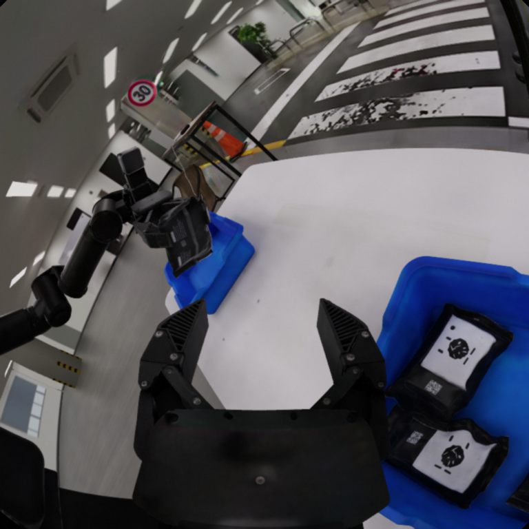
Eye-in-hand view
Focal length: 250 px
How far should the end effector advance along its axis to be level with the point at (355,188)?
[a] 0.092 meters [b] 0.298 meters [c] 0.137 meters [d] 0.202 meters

[b] 0.298 meters

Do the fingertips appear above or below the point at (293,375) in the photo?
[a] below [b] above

[b] above

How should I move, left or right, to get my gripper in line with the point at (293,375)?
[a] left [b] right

[b] right

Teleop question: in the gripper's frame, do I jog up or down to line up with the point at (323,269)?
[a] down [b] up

[a] down

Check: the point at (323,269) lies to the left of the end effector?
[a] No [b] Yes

[a] No

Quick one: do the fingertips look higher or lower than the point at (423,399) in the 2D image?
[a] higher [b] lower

[a] higher

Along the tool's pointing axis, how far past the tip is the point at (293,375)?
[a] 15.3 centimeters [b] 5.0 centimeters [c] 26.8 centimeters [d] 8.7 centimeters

[d] 8.7 centimeters

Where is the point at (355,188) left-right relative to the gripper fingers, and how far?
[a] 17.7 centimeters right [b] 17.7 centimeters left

[a] 17.7 centimeters right

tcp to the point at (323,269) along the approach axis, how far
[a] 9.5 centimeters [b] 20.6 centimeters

[b] 20.6 centimeters

